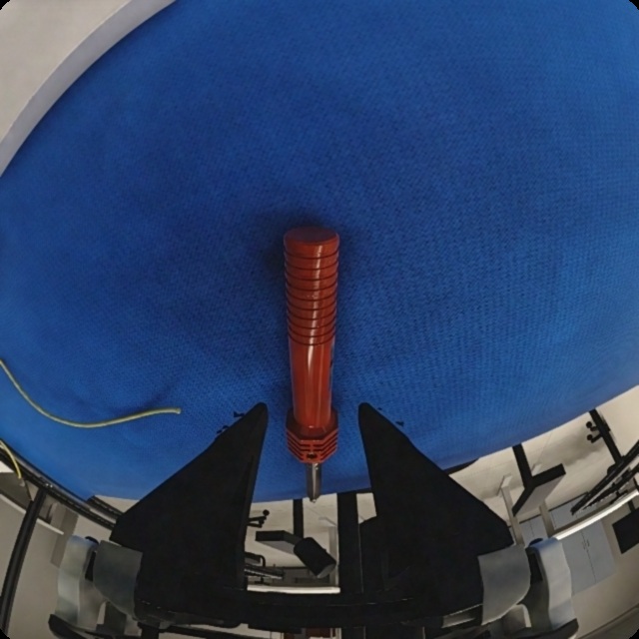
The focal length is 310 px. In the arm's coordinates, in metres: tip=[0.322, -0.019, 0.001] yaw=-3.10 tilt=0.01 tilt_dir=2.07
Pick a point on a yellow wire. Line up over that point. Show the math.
Yellow wire: at (102, 423)
Spot straight below the gripper: (313, 383)
Offset right in the picture ~ -0.142 m
Offset up in the picture ~ -0.045 m
Picture right, in the arm's axes = (cos(yaw), sin(yaw)) = (cos(-3.10), sin(-3.10)) = (-0.999, -0.042)
Picture up, in the arm's axes = (-sin(yaw), cos(yaw)) = (0.042, -0.999)
Move = offset right * picture right + offset up * picture up = -0.142 * (-0.999, -0.042) + (-0.045) * (0.042, -0.999) = (0.140, 0.051) m
Target = tip + move = (0.322, -0.019) + (0.140, 0.051) = (0.462, 0.032) m
Distance to move = sqrt(0.140**2 + 0.051**2) = 0.149 m
Lined up before the move (within 0.02 m)? 0.149 >= 0.02, so no
